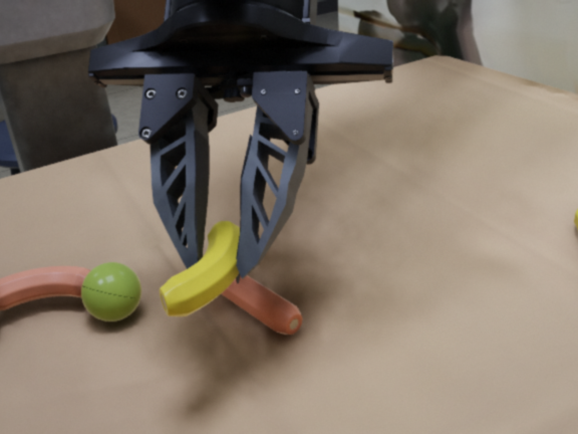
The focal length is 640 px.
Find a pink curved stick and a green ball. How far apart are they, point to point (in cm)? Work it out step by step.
Pink curved stick: pixel (59, 279), depth ~ 37.9 cm
Green ball: pixel (105, 294), depth ~ 35.4 cm
Difference across the image ~ 3.4 cm
Depth difference = 37.9 - 35.4 = 2.5 cm
Distance = sqrt(difference across the image**2 + depth difference**2) = sqrt(3.4**2 + 2.5**2) = 4.2 cm
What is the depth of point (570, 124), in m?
0.57
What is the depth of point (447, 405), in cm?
30.0
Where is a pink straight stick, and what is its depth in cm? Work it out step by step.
Location: (266, 299)
Opposite edges: (255, 317), (273, 291)
Size in pixels = sqrt((273 - 255)**2 + (317 - 291)**2) = 32 px
Physical size ~ 1.8 cm
Distance = focal length * physical size / size in pixels = 640 * 1.8 / 32 = 36.0 cm
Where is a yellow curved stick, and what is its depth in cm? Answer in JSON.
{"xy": [195, 278], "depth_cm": 27.1}
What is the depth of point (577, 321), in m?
0.34
